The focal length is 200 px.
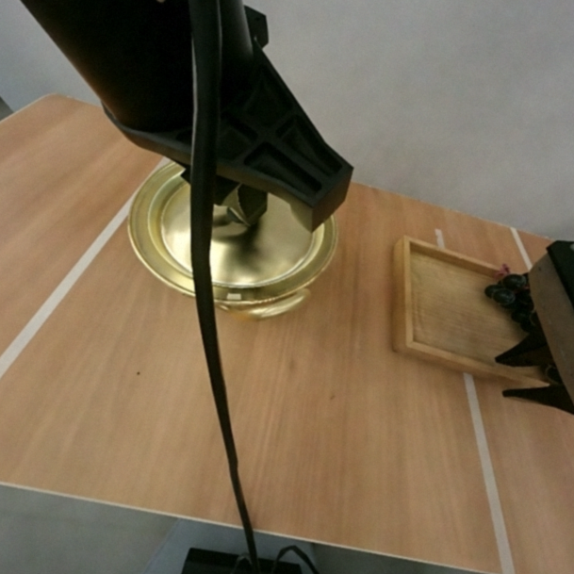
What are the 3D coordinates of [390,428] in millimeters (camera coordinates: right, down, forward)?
(101, 137, 196)

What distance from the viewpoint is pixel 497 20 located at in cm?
19.6

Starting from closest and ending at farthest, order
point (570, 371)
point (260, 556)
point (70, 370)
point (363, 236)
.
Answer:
point (570, 371) → point (70, 370) → point (363, 236) → point (260, 556)

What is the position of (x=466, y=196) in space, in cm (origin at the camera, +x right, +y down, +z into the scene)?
(30.6, -15.4, 34.7)

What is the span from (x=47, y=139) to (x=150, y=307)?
1.013ft

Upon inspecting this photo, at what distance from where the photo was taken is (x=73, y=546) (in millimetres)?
595

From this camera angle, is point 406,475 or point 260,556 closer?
point 406,475

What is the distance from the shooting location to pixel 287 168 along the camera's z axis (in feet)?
0.235

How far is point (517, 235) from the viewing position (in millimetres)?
372

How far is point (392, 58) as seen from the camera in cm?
23.0

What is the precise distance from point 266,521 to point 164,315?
0.192 meters

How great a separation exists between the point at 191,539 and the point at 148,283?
2.185 ft

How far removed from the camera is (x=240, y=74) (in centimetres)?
7.4

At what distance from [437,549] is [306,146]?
0.300 m

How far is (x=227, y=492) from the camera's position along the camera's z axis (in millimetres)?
158

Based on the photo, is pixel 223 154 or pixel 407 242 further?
pixel 407 242

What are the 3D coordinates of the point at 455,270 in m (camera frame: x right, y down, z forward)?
(0.243, -0.024, 0.291)

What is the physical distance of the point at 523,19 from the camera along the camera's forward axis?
0.193 meters

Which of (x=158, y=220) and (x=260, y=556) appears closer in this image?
(x=158, y=220)

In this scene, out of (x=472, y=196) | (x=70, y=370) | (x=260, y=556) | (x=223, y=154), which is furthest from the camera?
(x=260, y=556)

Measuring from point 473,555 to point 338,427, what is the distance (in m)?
0.138

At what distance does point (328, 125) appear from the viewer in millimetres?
297

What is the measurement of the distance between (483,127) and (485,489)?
0.409 metres
